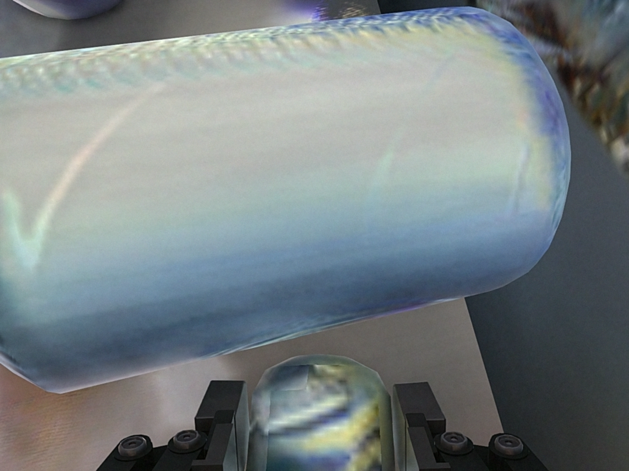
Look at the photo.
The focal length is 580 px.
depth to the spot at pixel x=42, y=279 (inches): 3.7
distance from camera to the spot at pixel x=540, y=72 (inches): 4.4
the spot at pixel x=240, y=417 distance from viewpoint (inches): 5.0
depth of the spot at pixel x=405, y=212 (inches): 4.1
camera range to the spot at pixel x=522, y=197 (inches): 4.3
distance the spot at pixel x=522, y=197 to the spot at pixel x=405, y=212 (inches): 0.9
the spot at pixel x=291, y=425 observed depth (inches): 4.9
